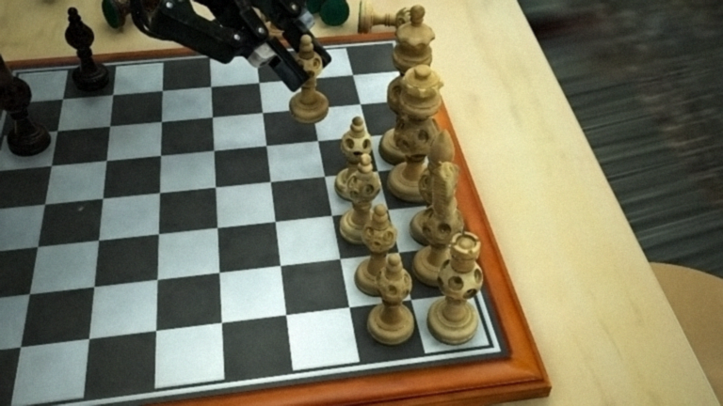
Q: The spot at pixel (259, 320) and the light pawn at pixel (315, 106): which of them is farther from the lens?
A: light pawn at pixel (315, 106)
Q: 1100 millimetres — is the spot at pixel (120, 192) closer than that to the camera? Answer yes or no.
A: yes
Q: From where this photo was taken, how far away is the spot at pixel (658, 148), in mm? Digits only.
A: 2079
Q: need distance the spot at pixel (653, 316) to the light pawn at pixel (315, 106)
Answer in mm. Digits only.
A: 272
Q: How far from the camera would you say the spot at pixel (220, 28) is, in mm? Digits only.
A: 504
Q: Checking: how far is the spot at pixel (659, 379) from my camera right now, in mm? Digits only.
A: 474
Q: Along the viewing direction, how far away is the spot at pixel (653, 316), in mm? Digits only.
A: 508
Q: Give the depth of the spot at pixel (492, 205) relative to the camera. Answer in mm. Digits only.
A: 576
